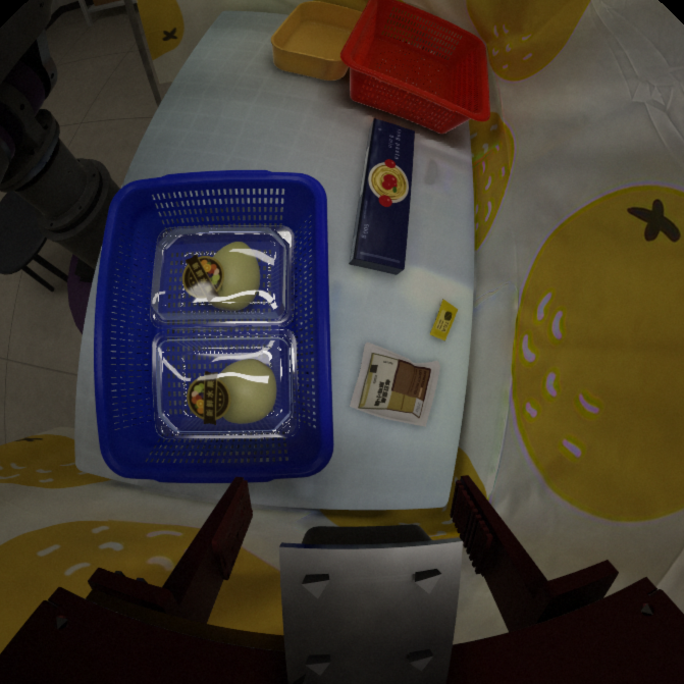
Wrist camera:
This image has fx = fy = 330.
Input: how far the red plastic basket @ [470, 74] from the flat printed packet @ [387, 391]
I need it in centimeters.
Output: 65.5 cm
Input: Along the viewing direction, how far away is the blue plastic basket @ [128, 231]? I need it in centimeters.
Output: Roughly 33.2 cm.
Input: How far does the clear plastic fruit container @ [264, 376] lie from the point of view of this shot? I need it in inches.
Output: Estimated at 14.0 in.
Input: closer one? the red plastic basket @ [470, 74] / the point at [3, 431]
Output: Going with the red plastic basket @ [470, 74].
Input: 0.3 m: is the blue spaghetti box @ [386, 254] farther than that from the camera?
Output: yes
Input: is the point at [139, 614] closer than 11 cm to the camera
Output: yes
